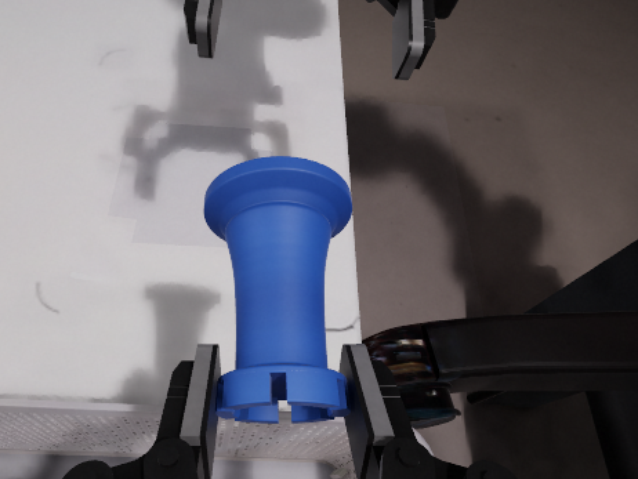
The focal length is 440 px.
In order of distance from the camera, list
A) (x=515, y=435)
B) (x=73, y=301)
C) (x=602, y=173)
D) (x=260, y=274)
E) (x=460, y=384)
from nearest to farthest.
1. (x=260, y=274)
2. (x=73, y=301)
3. (x=460, y=384)
4. (x=515, y=435)
5. (x=602, y=173)

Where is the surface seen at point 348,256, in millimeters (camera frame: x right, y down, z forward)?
(24, 16, 401)

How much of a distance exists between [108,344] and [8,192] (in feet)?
0.595

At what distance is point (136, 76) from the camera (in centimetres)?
47.5

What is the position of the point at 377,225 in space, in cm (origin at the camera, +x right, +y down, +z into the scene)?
(16.8, -3.8, 138.3)

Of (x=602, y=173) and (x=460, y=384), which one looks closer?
(x=460, y=384)

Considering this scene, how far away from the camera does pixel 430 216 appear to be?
144.0 cm

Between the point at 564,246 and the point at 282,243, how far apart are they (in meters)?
1.522

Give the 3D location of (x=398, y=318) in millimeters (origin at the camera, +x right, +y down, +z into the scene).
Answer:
(207, 218, 1228)

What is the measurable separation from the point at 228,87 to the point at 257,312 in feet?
1.352

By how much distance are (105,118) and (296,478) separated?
15.08 inches

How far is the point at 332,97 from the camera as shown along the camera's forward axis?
0.510 metres

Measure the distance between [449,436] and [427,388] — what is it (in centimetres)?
59.7

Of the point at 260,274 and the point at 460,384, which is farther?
the point at 460,384

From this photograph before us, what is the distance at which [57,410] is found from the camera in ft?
0.599

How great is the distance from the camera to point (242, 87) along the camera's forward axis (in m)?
0.494

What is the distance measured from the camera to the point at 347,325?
1.196ft

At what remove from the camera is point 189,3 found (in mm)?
195

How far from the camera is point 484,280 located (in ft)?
4.415

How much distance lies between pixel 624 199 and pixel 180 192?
166.4 cm

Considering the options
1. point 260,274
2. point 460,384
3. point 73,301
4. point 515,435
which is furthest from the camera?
point 515,435

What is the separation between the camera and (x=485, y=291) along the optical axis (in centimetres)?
132.6
